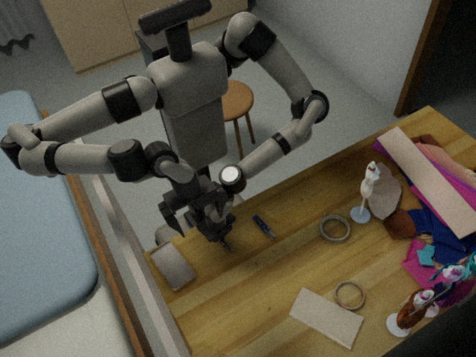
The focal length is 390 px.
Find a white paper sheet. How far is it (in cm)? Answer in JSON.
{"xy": [326, 311], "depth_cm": 107.6}
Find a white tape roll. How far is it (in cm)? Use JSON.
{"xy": [327, 238], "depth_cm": 119.9}
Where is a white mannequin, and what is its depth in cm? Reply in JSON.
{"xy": [370, 176], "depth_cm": 104.9}
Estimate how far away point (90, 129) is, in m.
0.873
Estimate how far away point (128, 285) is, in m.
1.946
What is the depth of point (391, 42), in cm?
229.4
